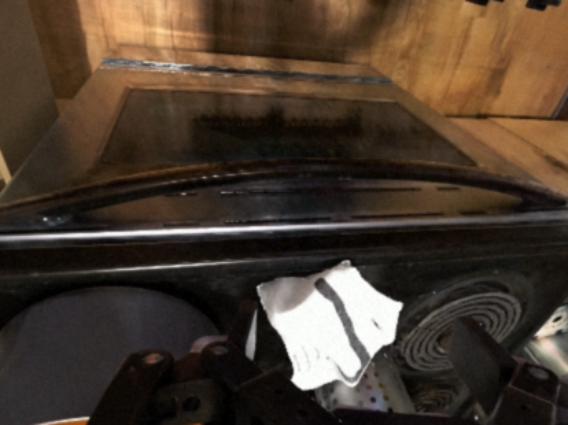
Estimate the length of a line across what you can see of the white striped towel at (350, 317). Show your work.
Actual size ≈ 13.5 cm
Endpoints: (284, 343), (395, 301)
Size in pixels = √((395 - 284)² + (343 - 301)²) = 119 px
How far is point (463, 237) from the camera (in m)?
0.429
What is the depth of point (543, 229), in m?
0.467
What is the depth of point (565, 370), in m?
0.636
